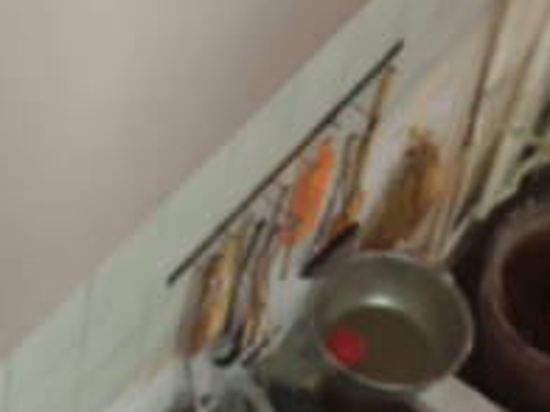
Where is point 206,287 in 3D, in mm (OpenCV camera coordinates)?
(-100, 119, 2926)

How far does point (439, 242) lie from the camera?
13.132 feet

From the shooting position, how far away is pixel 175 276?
2.833 metres

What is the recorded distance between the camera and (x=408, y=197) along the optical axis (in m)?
3.636

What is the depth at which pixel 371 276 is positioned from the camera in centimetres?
363.6

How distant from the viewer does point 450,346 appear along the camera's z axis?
358.3 centimetres

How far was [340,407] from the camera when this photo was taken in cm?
368.9

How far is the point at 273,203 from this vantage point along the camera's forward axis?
293.6 cm

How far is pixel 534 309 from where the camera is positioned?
14.300ft

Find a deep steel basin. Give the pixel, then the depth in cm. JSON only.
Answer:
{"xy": [369, 290], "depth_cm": 364.8}
